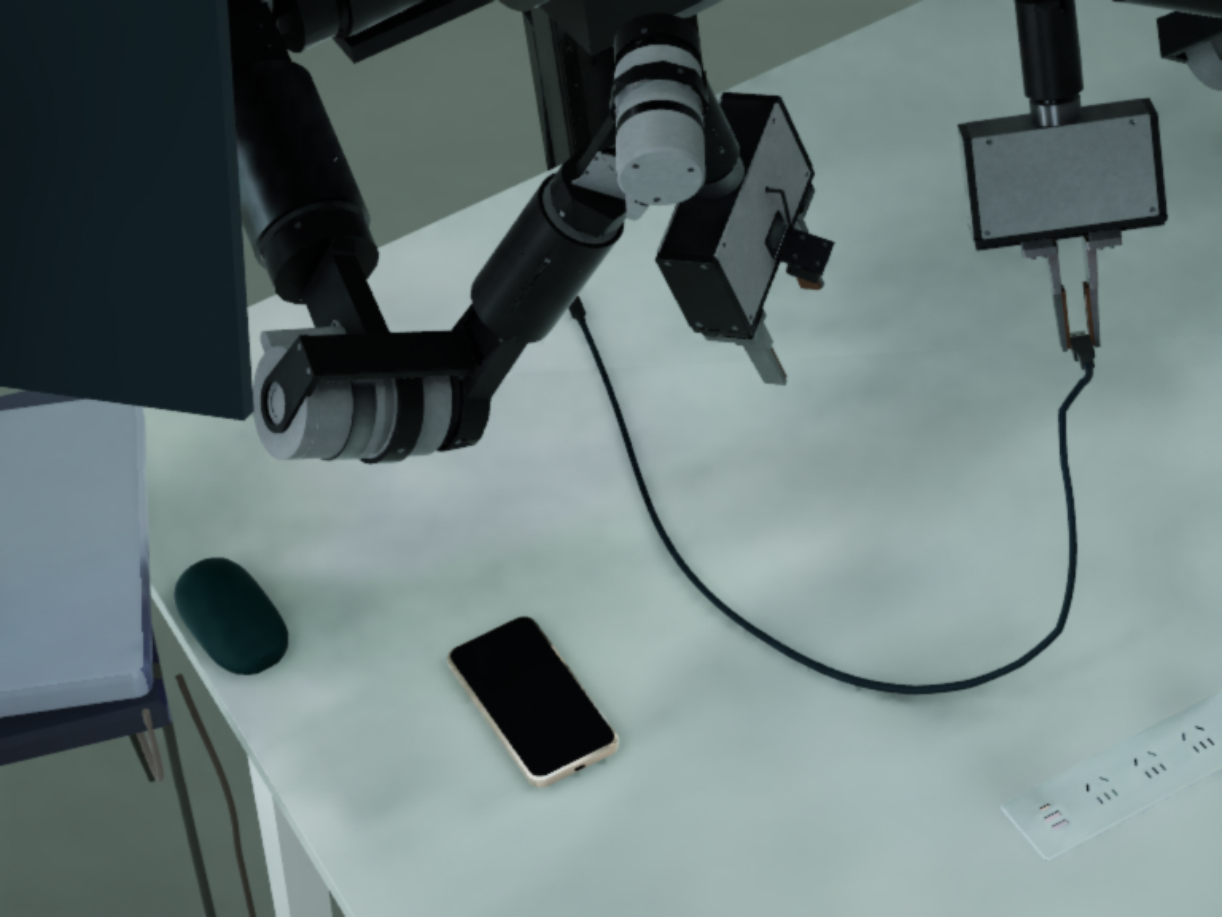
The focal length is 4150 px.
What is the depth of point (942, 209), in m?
3.404
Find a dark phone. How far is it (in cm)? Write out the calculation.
Position in the image: (557, 720)
Opposite edges: (493, 729), (572, 673)
Size in pixels = sqrt((572 - 493)^2 + (729 - 673)^2) = 97 px
True size ≈ 7.4 cm
Distance = focal length * true size / size in pixels = 4150 * 7.4 / 97 = 316.6 cm
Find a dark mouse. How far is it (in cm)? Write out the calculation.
Position in the image: (229, 604)
Opposite edges: (198, 641), (263, 592)
Size in pixels = sqrt((263 - 198)^2 + (641 - 592)^2) = 81 px
True size ≈ 6.2 cm
Distance = focal length * true size / size in pixels = 4150 * 6.2 / 81 = 317.7 cm
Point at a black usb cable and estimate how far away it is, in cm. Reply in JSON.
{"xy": [1062, 417], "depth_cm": 296.5}
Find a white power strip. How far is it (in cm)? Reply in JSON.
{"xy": [1194, 749], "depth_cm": 298.0}
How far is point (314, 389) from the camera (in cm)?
276.5
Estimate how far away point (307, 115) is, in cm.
292.2
